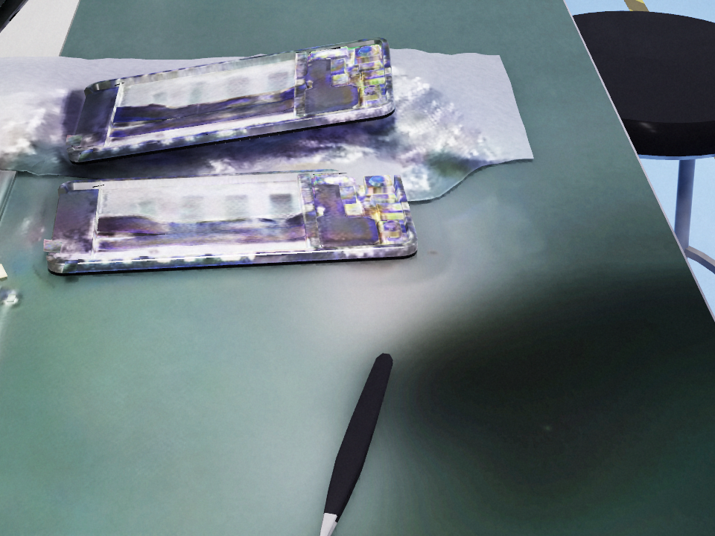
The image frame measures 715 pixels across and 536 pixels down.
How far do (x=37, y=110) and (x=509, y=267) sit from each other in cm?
27.3

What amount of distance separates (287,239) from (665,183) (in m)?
1.652

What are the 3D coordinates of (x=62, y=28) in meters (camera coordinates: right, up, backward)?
(-0.181, 0.146, -0.800)

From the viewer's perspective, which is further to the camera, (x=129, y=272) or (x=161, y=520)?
(x=129, y=272)

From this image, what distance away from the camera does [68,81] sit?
72.6cm

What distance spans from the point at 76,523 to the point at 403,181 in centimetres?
25.8

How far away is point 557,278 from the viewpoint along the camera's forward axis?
1.886 feet

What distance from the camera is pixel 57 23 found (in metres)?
0.807

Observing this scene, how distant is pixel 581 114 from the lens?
710 millimetres

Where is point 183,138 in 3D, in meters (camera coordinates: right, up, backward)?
(-0.085, 0.063, -0.640)

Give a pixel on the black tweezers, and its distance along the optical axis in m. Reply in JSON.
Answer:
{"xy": [348, 454], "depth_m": 0.467}

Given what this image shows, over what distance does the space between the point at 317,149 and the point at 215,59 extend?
0.464 feet

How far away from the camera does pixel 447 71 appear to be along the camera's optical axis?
2.340 ft

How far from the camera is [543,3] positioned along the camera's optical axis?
2.770 feet

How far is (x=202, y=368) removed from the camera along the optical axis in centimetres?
51.8

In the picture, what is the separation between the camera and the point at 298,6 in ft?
2.751

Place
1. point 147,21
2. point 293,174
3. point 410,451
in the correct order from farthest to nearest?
1. point 147,21
2. point 293,174
3. point 410,451

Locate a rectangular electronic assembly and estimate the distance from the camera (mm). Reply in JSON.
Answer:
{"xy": [252, 201], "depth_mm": 620}

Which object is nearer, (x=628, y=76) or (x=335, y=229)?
(x=335, y=229)
